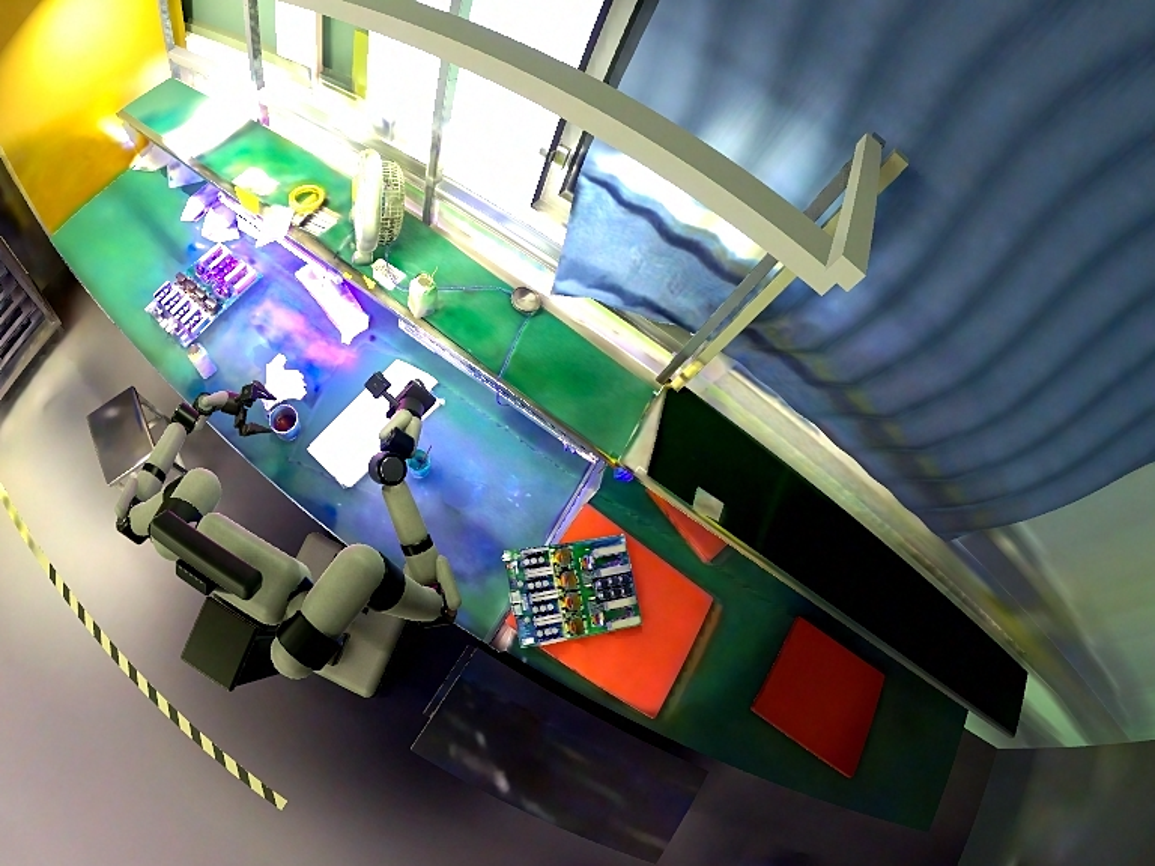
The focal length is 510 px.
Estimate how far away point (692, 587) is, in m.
1.42
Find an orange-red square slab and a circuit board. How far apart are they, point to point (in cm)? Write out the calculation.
Orange-red square slab: pixel (644, 657), depth ≈ 129.6 cm
Circuit board: pixel (569, 602), depth ≈ 125.5 cm
Difference across the image ≈ 27.6 cm
Depth difference = 129.6 − 125.5 = 4.1 cm
Straight-line distance = √(difference across the image² + depth difference²) = √(27.6² + 4.1²) = 27.9 cm
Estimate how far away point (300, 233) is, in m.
1.16
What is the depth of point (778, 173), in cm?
80.6
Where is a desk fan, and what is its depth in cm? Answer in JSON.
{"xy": [364, 179], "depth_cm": 98.1}
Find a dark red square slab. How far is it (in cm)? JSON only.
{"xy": [815, 693], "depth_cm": 139.8}
